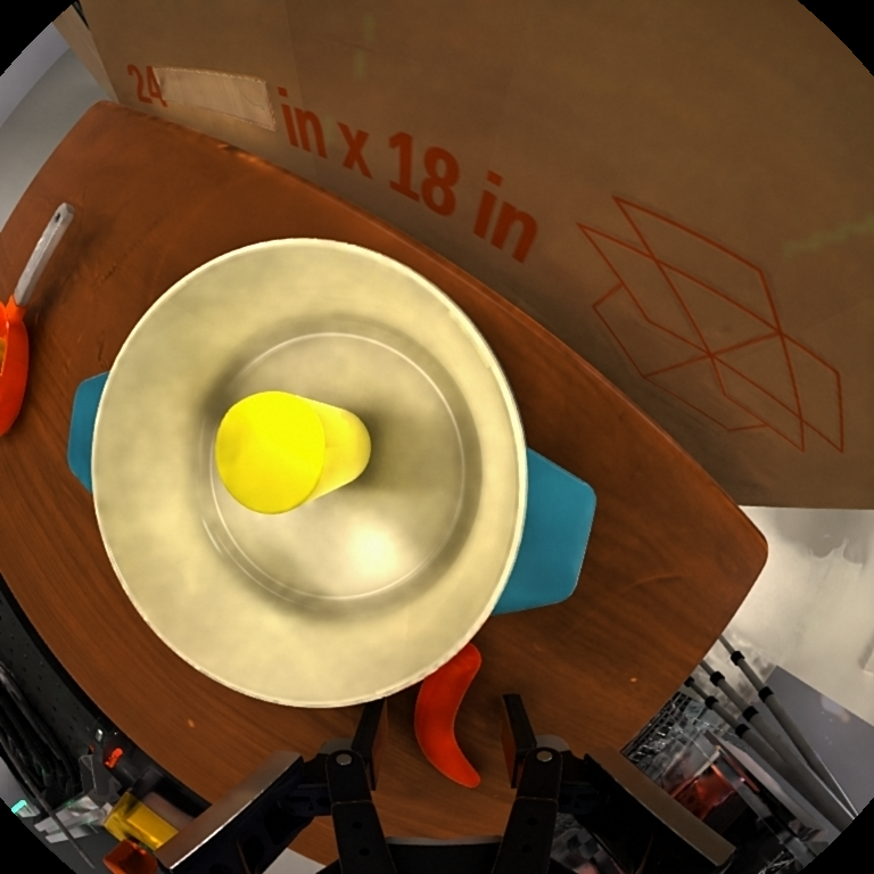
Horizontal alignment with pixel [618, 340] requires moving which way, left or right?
Right.
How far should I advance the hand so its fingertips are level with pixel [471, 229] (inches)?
About 1 in.
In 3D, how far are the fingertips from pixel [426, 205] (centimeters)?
About 22 cm.
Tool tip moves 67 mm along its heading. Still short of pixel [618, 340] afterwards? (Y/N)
N.
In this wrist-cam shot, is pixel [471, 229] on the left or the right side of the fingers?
Right.
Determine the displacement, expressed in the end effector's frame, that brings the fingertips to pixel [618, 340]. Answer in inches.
3 in right, 6 in up, 1 in forward.
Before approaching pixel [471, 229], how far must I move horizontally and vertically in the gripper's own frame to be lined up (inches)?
1 in right, 8 in up.
